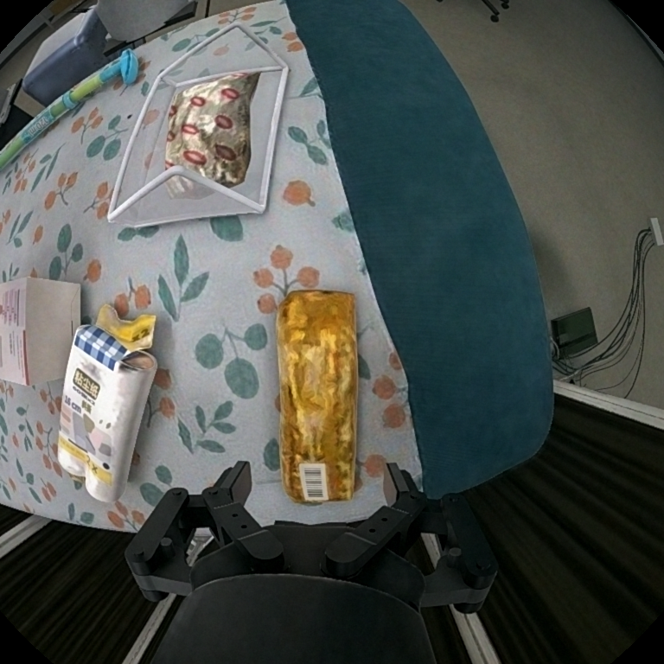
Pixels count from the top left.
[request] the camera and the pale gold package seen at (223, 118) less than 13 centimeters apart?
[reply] No
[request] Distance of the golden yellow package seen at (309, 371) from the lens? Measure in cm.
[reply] Around 22.8 centimeters
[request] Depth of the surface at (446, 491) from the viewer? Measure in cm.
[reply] Around 26.3 centimeters
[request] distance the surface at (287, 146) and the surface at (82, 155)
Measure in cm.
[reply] Around 29.2 centimeters
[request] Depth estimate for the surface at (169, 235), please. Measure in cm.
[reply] Around 25.2 centimeters
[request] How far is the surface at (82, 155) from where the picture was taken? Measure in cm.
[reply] Around 24.7 centimeters
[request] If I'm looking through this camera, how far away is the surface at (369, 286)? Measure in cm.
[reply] Around 25.5 centimeters
